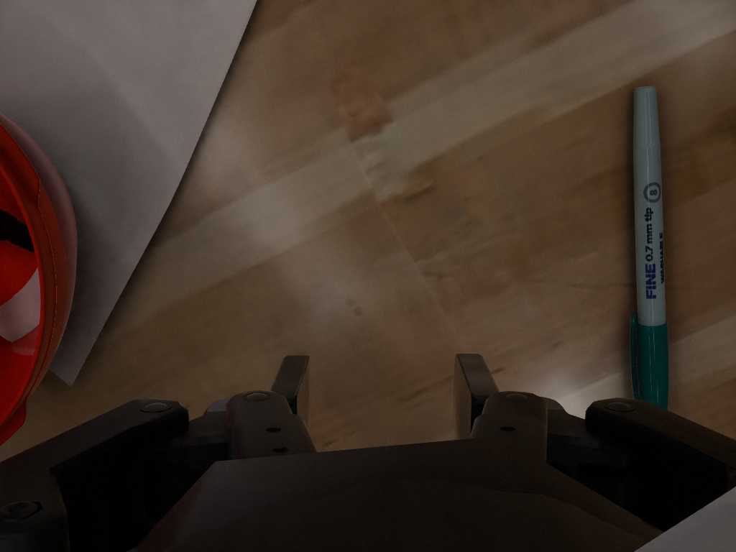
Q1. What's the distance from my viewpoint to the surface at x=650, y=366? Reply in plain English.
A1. 325 mm.

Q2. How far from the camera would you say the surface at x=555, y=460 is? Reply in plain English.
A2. Looks like 152 mm.

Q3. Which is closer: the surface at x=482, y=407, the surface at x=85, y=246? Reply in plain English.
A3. It looks like the surface at x=482, y=407 is nearer.

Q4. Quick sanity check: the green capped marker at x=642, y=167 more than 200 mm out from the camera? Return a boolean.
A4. True

